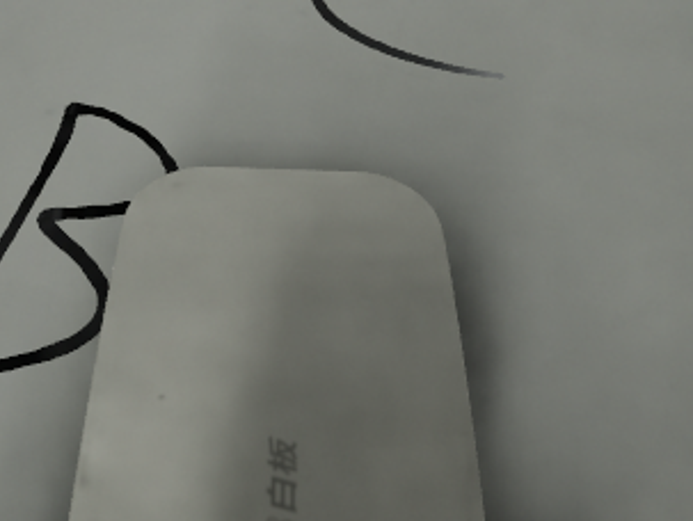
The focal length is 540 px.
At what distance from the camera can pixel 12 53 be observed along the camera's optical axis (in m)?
0.139

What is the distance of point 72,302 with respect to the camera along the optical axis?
11.1cm

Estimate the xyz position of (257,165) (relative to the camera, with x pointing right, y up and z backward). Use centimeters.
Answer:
(-2.5, 2.3, -13.5)

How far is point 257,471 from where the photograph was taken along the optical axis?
7.4 centimetres

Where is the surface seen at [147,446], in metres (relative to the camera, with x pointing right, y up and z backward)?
(-0.030, -0.028, -0.073)

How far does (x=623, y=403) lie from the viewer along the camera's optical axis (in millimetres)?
123

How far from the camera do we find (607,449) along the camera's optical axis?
11.8 cm

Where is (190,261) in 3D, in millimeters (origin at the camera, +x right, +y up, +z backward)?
(-28, -1, -90)

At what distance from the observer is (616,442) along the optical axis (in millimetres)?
119

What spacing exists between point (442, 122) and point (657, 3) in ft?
0.271

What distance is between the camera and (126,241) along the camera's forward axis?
92 mm

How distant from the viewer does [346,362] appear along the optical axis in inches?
3.34

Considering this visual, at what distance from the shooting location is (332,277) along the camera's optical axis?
3.66 inches
